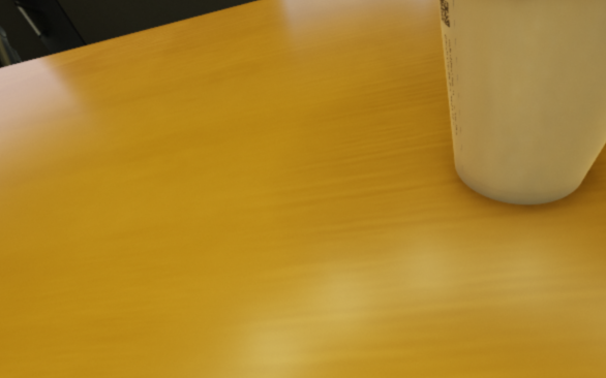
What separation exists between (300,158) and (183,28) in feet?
1.21

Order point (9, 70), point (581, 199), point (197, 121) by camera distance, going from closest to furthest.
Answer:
point (581, 199)
point (197, 121)
point (9, 70)

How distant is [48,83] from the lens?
0.48m

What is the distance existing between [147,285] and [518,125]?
194 mm

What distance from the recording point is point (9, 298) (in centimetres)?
21.5

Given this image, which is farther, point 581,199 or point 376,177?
point 376,177

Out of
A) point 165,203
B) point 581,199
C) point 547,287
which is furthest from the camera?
point 165,203

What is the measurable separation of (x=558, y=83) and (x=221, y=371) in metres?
0.17

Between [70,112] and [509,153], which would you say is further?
[70,112]

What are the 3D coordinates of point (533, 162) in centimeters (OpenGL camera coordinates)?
(9.8, 1.1, -15.7)

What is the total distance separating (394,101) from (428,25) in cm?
12.4

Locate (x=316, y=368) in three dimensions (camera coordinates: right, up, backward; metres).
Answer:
(0.006, -0.073, -0.148)

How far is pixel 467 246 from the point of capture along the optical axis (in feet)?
0.56

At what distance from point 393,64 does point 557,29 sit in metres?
0.20

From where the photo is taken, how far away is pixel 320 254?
0.19m

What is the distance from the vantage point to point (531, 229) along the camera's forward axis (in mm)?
170

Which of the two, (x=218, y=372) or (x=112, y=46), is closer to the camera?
(x=218, y=372)

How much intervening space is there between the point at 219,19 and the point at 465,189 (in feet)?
1.41

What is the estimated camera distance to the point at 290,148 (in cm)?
25.6

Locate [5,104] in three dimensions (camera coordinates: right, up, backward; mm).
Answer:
(-372, 105, -457)

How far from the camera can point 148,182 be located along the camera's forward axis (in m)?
0.27

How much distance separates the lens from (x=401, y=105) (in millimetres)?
261

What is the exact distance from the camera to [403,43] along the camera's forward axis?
1.069 ft
